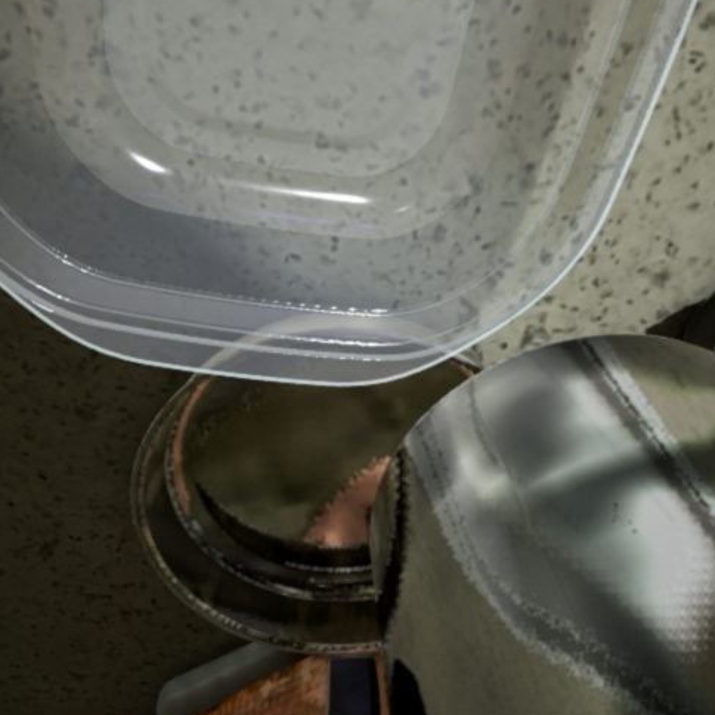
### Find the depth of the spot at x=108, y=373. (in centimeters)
From the viewpoint of this photo, the spot at x=108, y=373 is 21 centimeters away.

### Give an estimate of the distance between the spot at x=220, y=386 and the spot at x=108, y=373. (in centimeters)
The spot at x=220, y=386 and the spot at x=108, y=373 are 4 centimeters apart.

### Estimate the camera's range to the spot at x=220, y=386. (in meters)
Along the camera's viewing axis, the spot at x=220, y=386 is 0.21 meters out.

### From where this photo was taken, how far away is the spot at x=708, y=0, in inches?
The estimated depth of the spot at x=708, y=0 from the camera is 6 inches.

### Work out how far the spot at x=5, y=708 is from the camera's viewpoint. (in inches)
The distance between the lens and the spot at x=5, y=708 is 11 inches.

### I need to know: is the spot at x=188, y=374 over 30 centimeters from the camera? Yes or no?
no

